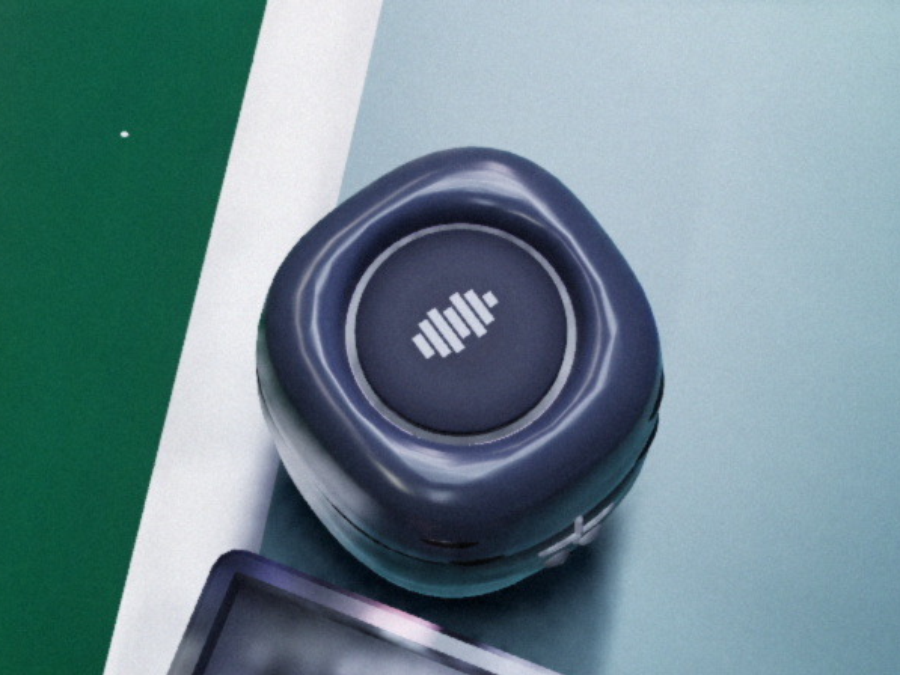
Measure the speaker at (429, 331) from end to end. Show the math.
Actual size ≈ 12.6 cm
Endpoints: (336, 206), (588, 542)
Size in the image = √((588 - 336)² + (542 - 206)²) = 420 px
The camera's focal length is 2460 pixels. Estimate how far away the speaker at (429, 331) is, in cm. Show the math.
Distance = focal length · actual size / size in the image = 2460 · 12.6 / 420 = 73.8 cm
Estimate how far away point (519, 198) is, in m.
0.70
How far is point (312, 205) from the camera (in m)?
0.85
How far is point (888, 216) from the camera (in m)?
0.84
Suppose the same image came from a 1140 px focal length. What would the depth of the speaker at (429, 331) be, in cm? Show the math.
Distance = focal length · actual size / size in the image = 1140 · 12.6 / 420 = 34.2 cm
